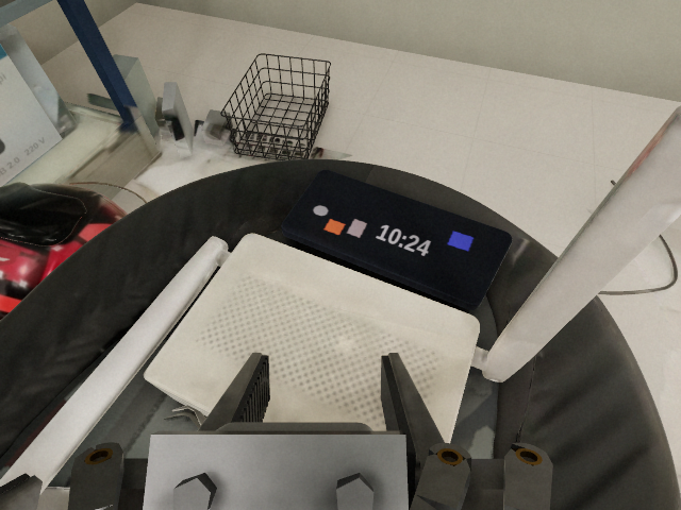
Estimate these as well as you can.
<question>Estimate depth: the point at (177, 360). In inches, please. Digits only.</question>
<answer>8</answer>
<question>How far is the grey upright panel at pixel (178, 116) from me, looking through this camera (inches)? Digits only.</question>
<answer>34</answer>
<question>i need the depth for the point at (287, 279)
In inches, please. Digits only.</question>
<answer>9</answer>
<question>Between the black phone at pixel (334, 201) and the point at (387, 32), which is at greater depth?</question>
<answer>point at (387, 32)</answer>
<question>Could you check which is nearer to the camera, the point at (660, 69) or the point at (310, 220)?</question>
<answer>point at (310, 220)</answer>
